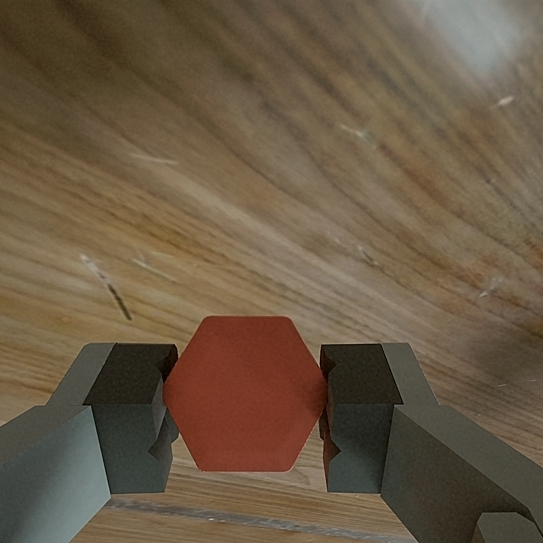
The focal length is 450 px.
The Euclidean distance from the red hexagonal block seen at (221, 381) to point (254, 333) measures 0.9 centimetres.
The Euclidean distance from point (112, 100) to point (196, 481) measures 27.3 centimetres.
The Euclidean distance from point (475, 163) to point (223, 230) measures 8.8 centimetres.
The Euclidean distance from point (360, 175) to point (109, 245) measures 8.9 centimetres.
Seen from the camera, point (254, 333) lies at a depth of 6.9 centimetres.
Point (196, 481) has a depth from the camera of 31.5 centimetres.
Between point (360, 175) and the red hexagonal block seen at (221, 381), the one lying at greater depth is point (360, 175).
